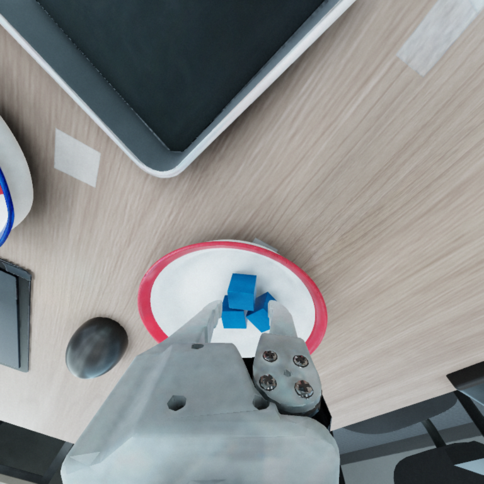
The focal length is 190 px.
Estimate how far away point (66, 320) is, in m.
0.23
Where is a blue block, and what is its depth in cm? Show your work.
Location: (239, 284)
Edges: (240, 309), (243, 274)
Apparent span = √((243 - 240)² + (309 - 274)²) = 35 px
Physical span ≈ 2.8 cm
Distance from the camera = focal length · physical span / apparent span = 190 · 2.8 / 35 = 15.2 cm
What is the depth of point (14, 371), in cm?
31.5
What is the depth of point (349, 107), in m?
0.10
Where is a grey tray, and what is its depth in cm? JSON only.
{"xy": [127, 128], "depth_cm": 10.5}
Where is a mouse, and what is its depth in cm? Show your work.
Location: (103, 351)
Edges: (70, 372), (119, 323)
Apparent span = √((119 - 70)² + (372 - 323)²) = 69 px
Physical span ≈ 7.5 cm
Distance from the camera = focal length · physical span / apparent span = 190 · 7.5 / 69 = 20.7 cm
